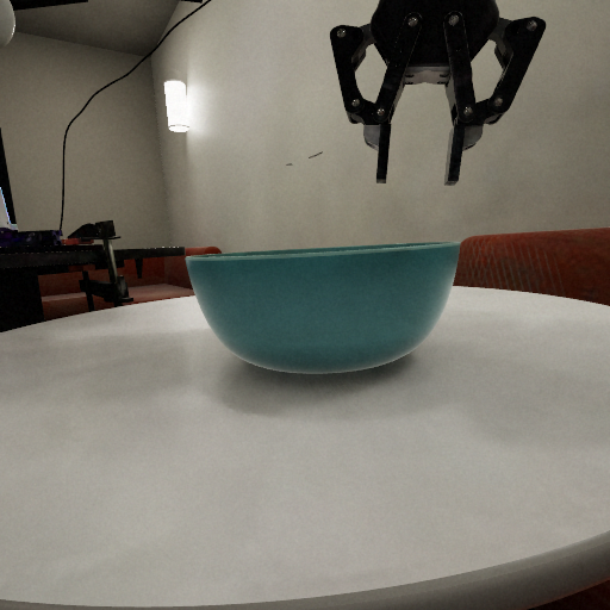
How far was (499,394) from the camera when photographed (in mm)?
178

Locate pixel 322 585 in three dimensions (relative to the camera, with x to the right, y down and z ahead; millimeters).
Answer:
(4, 61, 84)

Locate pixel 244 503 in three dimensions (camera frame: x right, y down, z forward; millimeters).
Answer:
(-18, 58, 113)

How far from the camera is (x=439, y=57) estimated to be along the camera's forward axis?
0.859ft

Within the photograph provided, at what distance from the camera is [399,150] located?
4.543 feet

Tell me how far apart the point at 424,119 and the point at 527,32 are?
1151 mm

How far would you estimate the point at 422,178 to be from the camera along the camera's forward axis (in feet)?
4.329

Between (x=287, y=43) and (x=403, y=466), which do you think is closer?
(x=403, y=466)

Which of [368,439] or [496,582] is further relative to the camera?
[368,439]

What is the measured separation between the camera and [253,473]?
5.02 inches

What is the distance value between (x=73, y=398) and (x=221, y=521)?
0.460 ft

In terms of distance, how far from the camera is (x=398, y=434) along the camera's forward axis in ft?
0.484

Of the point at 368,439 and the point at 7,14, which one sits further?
the point at 7,14

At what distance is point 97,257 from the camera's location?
58.5cm

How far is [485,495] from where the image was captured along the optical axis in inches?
4.35

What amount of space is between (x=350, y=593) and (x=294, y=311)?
0.374 feet

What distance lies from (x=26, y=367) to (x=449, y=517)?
0.935 feet
